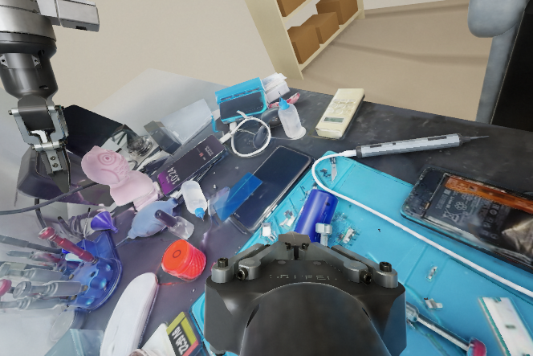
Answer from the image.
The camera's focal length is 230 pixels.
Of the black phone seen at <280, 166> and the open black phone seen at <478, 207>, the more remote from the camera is the black phone.
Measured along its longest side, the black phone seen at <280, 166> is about 0.148 m.
